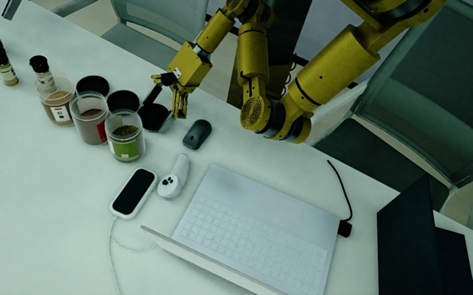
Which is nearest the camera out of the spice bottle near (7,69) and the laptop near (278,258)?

I'd say the laptop.

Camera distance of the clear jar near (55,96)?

Maybe 78.5 cm.

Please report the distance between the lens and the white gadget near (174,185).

Around 76.9 cm.

